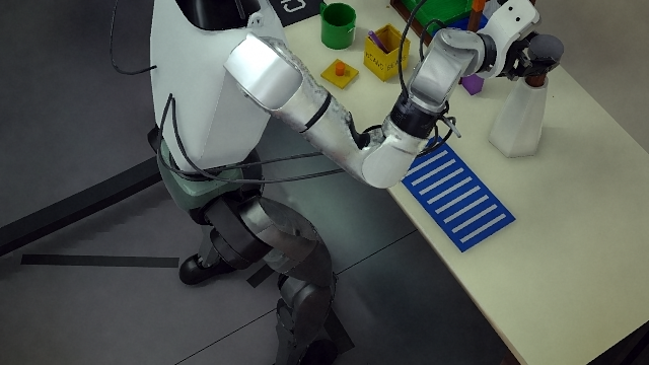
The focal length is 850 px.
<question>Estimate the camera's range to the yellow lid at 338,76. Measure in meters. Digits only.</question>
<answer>1.42</answer>
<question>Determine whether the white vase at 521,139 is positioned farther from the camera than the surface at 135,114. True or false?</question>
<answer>False.</answer>
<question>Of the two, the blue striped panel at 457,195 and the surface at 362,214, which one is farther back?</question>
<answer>surface at 362,214</answer>
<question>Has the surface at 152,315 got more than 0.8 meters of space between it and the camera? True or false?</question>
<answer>True.</answer>
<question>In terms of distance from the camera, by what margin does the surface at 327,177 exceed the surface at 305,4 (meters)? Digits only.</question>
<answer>0.74</answer>
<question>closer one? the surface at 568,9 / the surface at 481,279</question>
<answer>surface at 481,279</answer>
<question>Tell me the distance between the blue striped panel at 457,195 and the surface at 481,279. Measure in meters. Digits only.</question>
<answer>0.14</answer>
